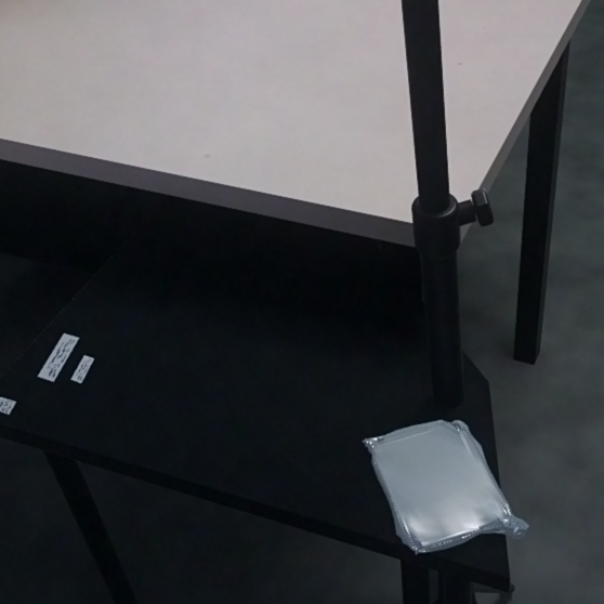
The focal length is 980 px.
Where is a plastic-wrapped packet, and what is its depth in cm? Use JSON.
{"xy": [445, 509], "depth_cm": 73.8}
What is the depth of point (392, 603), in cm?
142.1
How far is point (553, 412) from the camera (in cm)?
166.9
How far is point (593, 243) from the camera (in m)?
1.99
